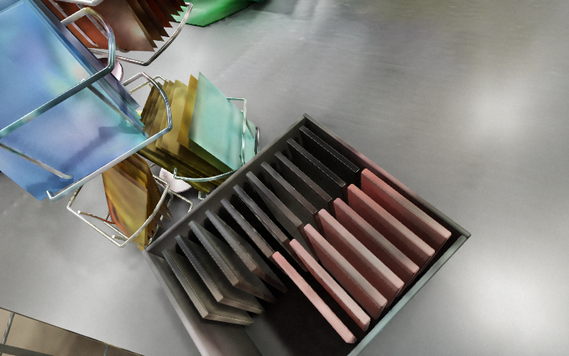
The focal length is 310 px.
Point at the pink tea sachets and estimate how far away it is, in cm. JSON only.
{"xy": [375, 231], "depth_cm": 15.3}
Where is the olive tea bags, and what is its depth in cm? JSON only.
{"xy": [184, 170], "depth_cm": 25.2}
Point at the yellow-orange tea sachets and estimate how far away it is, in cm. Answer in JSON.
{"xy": [125, 216], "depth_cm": 25.6}
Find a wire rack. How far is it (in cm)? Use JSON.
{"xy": [110, 61], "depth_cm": 12.6}
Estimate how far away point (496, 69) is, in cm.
28.3
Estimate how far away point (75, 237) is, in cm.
30.1
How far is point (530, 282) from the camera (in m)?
0.202
